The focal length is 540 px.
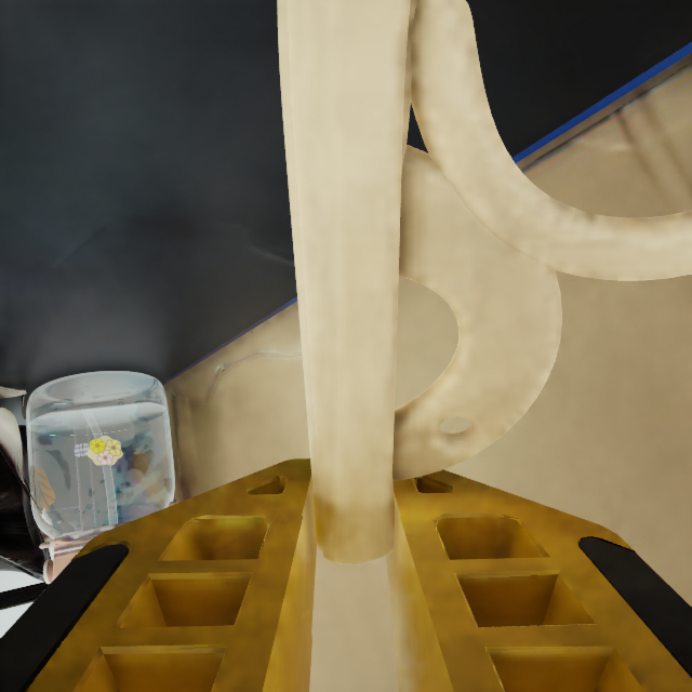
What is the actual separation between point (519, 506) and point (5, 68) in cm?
21.4

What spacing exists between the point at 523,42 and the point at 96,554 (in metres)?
0.243

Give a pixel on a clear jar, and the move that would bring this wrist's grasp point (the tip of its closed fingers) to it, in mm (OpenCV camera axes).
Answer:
(120, 438), offset (-188, 54, 358)

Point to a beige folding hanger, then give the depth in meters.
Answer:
(362,201), 0.051 meters

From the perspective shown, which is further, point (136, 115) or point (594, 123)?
point (594, 123)

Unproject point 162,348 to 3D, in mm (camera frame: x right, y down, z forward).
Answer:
(-155, 2, 458)

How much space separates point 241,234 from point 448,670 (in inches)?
11.59

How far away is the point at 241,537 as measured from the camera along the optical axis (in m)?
0.073

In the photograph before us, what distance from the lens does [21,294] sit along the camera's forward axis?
12.87 inches

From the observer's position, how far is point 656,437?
260mm

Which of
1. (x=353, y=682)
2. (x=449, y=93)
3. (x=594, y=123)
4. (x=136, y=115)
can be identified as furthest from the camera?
(x=353, y=682)

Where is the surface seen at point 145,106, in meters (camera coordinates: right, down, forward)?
(-0.079, -0.094, 0.213)

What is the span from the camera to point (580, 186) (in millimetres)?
288

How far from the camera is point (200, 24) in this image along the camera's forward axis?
18.5 cm

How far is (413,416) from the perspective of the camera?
0.230 feet

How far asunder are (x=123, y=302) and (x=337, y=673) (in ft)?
0.993

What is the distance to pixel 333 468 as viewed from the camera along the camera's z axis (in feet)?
0.236

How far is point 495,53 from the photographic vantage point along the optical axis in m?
0.226

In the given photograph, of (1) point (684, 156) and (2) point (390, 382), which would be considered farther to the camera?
(1) point (684, 156)
